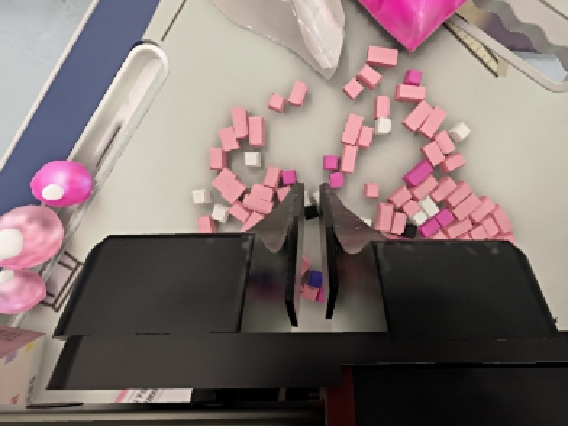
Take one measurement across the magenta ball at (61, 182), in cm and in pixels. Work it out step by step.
Actual span ≈ 2.5 cm
Opposite edges: (61, 160), (61, 205)
Span in pixels = 205 - 160 = 45 px
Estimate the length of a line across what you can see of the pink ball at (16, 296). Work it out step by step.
Actual span ≈ 2.4 cm
Opposite edges: (14, 269), (18, 312)
Span in pixels = √((18 - 14)² + (312 - 269)²) = 43 px
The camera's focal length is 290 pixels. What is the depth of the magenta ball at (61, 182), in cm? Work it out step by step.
Distance = focal length × actual span / span in pixels = 290 × 2.5 / 45 = 16.1 cm
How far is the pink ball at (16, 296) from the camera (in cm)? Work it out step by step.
Distance = focal length × actual span / span in pixels = 290 × 2.4 / 43 = 16.2 cm
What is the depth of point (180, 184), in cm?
17.1
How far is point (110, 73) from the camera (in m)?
0.165
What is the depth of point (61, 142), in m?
0.167
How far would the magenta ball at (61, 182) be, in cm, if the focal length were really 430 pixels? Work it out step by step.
Distance = focal length × actual span / span in pixels = 430 × 2.5 / 45 = 23.9 cm
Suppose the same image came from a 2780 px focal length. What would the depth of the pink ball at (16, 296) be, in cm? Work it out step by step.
Distance = focal length × actual span / span in pixels = 2780 × 2.4 / 43 = 155.2 cm
